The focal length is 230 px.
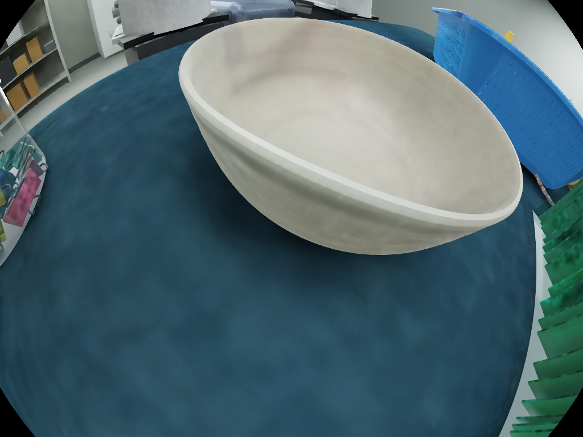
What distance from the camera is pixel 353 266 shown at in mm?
88

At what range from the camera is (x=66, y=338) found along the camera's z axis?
5.3 centimetres

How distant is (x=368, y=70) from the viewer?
10.4 centimetres

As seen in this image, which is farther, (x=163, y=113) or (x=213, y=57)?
(x=163, y=113)

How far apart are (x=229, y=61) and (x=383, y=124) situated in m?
0.086

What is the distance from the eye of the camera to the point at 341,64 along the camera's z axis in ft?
0.344

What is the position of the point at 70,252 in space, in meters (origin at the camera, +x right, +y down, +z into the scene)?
(-0.101, 0.016, 0.071)

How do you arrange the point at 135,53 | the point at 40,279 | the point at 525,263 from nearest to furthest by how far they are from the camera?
the point at 40,279 → the point at 525,263 → the point at 135,53

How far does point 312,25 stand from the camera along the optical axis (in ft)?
0.285

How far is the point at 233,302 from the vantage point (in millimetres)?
75

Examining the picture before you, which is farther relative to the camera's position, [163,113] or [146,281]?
[163,113]

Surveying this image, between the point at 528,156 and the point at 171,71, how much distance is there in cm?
37.4

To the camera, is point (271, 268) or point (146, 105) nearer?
point (271, 268)

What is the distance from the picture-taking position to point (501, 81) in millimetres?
120

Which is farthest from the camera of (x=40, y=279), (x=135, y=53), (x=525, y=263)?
(x=135, y=53)

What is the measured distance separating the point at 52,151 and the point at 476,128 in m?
0.253

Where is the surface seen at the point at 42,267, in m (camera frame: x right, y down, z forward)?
(-0.120, 0.023, 0.064)

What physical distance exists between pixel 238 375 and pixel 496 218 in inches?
3.25

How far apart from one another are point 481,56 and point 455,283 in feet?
0.629

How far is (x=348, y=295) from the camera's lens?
0.269 feet

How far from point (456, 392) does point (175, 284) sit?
0.415 ft

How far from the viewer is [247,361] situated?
0.066 m

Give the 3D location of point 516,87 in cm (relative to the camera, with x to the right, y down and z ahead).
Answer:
(20.3, -11.8, 11.3)
